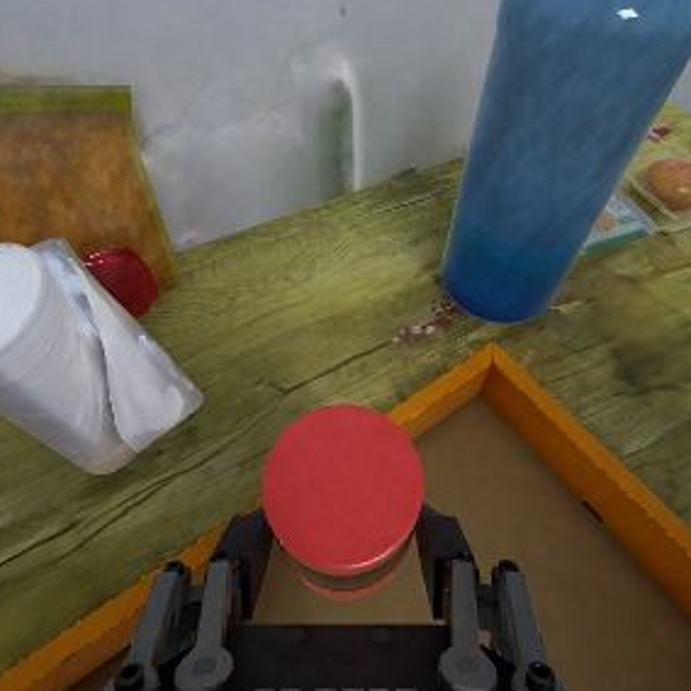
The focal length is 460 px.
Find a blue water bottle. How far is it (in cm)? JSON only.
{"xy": [597, 32], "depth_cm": 21.3}
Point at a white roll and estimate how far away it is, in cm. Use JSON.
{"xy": [64, 388], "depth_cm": 25.1}
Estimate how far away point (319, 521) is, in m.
0.145
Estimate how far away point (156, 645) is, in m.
0.096
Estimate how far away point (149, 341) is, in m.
0.306
